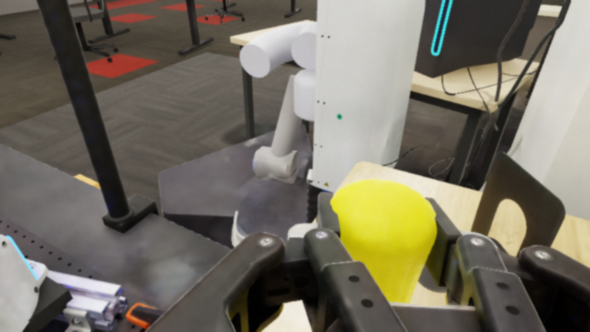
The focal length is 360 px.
distance the point at [244, 271] to the black metal bookend at pixel [528, 194] (inches) = 16.0
depth to the black metal bookend at pixel [528, 194] (inches) = 15.9
the point at [246, 194] distance to camera (inches) = 60.0
the point at [465, 196] camera distance (inches) = 24.4
